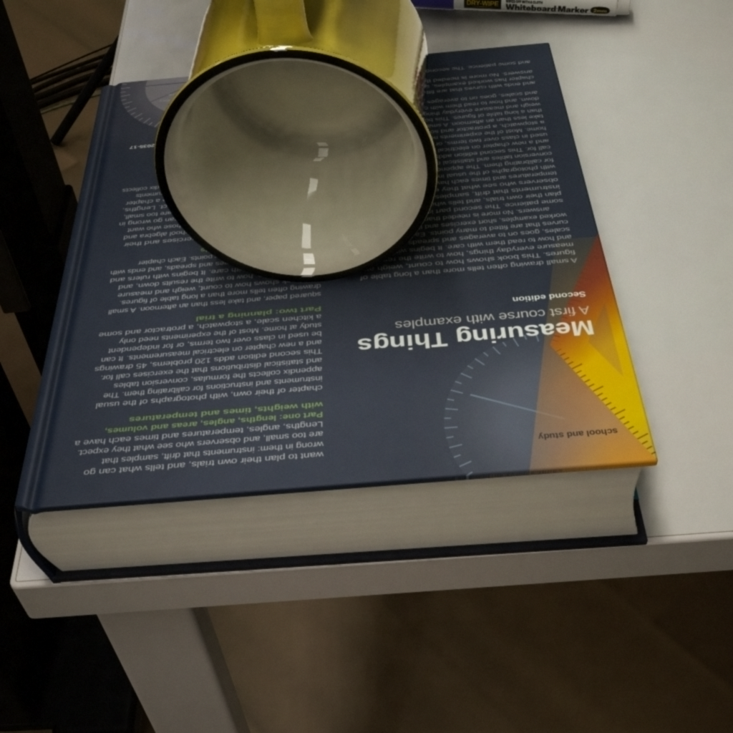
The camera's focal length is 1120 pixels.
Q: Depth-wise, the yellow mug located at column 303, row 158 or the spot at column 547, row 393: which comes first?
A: the spot at column 547, row 393
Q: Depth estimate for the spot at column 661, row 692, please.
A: 1104 mm
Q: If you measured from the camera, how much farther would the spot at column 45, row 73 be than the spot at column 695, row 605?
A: 732 mm
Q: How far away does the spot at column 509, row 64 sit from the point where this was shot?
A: 499 mm
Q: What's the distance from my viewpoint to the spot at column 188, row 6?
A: 640 mm
